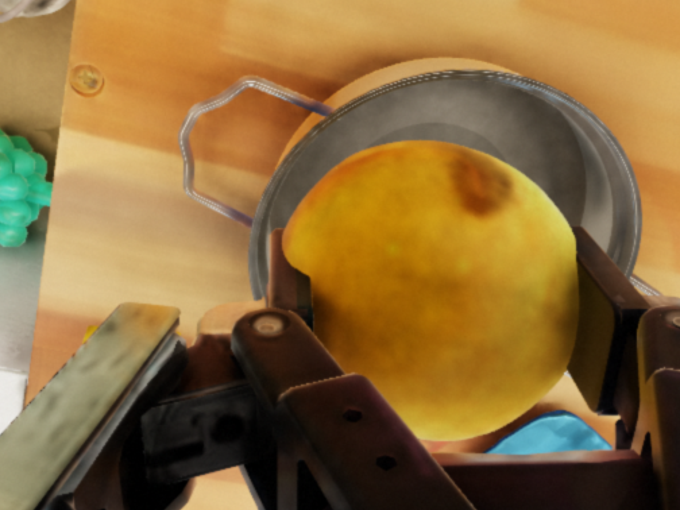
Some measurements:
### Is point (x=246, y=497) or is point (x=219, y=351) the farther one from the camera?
Point (x=246, y=497)

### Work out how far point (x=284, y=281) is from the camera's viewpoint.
13.9 cm

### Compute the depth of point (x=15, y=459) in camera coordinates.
8.6 cm

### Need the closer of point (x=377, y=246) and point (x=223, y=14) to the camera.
Point (x=377, y=246)

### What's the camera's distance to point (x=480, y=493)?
9.3 cm

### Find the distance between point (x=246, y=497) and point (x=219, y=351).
17.8 cm

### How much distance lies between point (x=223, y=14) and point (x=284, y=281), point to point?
8.8 cm

